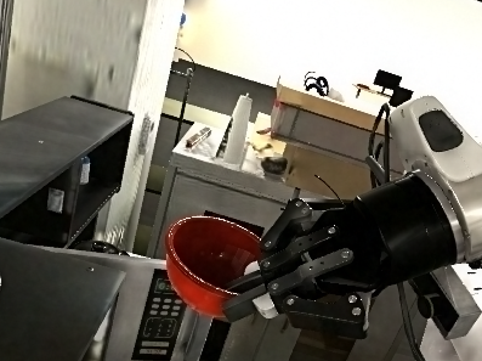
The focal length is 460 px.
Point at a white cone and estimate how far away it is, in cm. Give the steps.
Pixel: (239, 127)
Edges: (226, 162), (251, 99)
Size in the image = √((251 − 226)² + (162 − 99)²) = 68 px
Physical size ≈ 20.3 cm
Depth = focal length × physical size / size in the image = 460 × 20.3 / 68 = 137.3 cm
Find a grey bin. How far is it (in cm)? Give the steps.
Pixel: (334, 142)
Edges: (316, 152), (328, 116)
Size in the image = √((328 − 316)² + (152 − 116)²) = 38 px
Physical size ≈ 10.7 cm
Depth = focal length × physical size / size in the image = 460 × 10.7 / 38 = 129.5 cm
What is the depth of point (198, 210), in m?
1.421
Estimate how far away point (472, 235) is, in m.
0.316
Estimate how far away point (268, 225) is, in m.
1.431
